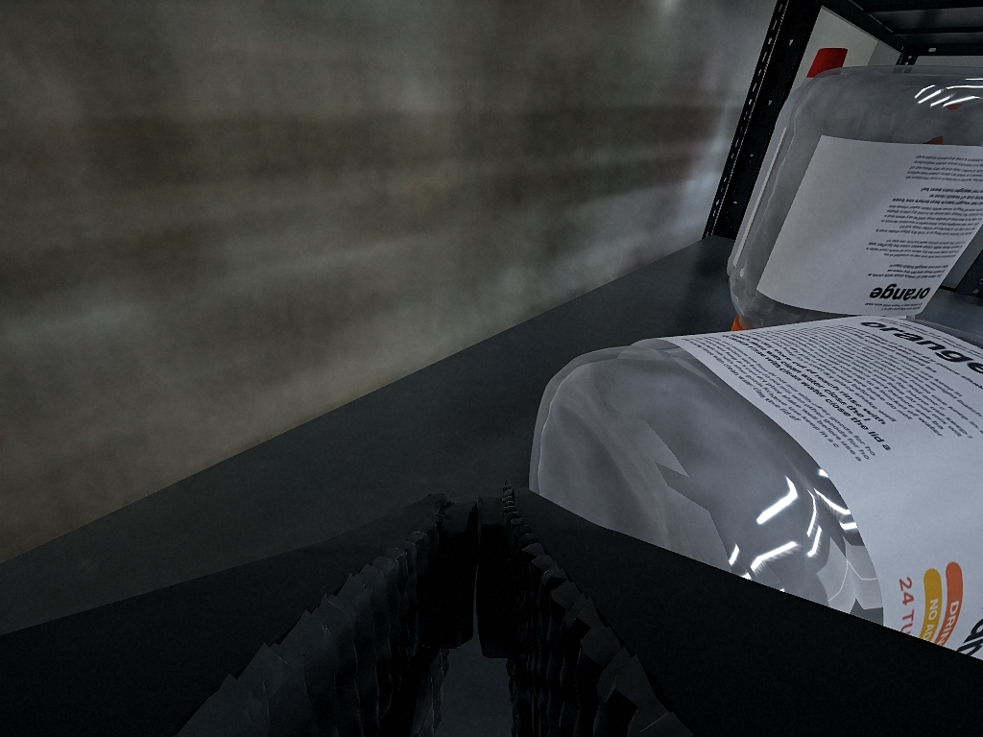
* **the surface at (x=808, y=381) distance from fingertips:** 12.9 cm
* **the surface at (x=69, y=543) alignment move from the gripper axis:** left 22.4 cm / down 9.5 cm
* **the surface at (x=736, y=259) alignment move from the gripper axis:** right 24.8 cm / up 6.2 cm
* **the surface at (x=736, y=259) axial distance ahead of gripper:** 36.8 cm
* **forward gap from fingertips along the gripper's axis to the surface at (x=69, y=543):** 13.3 cm
